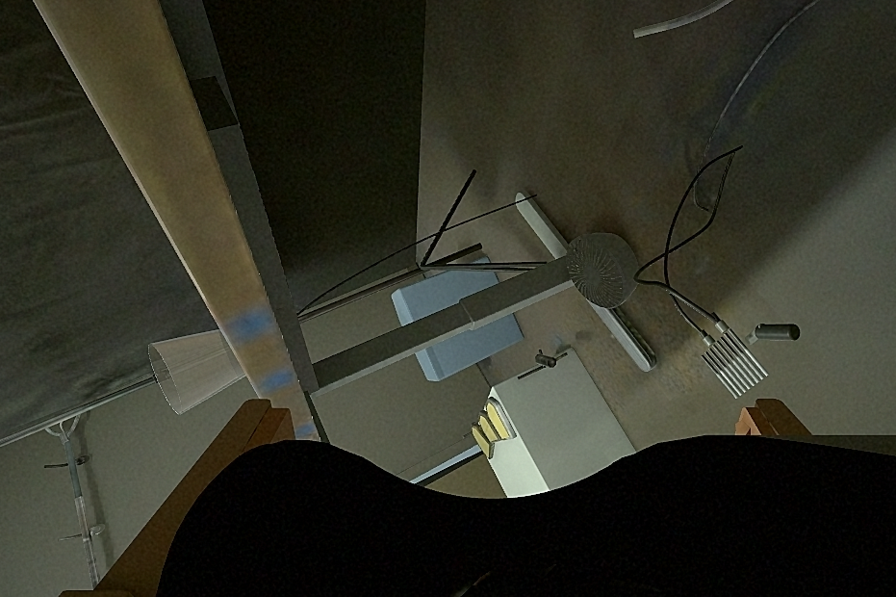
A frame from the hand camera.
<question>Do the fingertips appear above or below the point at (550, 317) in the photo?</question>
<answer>The fingertips appear below the point at (550, 317) in the photo.</answer>
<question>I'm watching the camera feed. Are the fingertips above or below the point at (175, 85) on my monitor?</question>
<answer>In the photo, the fingertips are below the point at (175, 85).</answer>
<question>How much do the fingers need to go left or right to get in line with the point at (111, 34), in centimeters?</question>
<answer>Approximately 9.8 centimeters to the left.</answer>
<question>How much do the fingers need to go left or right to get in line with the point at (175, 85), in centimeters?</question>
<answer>Approximately 9.3 centimeters to the left.</answer>
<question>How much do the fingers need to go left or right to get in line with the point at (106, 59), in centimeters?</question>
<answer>Approximately 10.2 centimeters to the left.</answer>
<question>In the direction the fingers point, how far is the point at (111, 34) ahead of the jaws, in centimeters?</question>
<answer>About 7.7 centimeters.</answer>
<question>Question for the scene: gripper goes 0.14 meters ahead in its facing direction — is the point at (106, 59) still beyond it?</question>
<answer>nope</answer>
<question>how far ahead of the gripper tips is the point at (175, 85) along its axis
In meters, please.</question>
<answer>0.091 meters.</answer>
